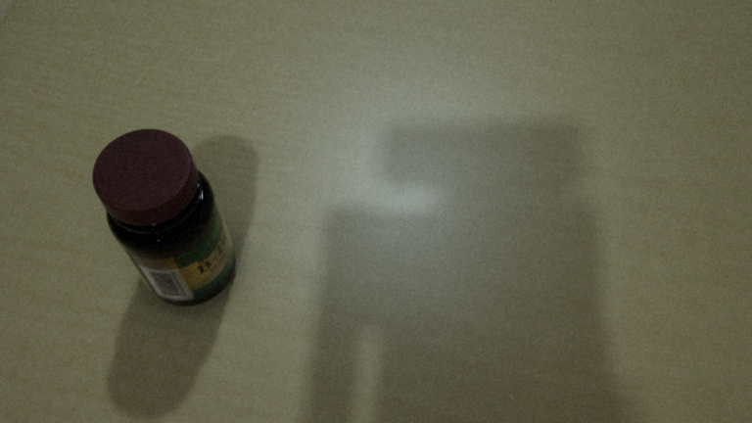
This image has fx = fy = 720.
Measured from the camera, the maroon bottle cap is 29.2 cm away.
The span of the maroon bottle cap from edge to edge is 3.9 cm.
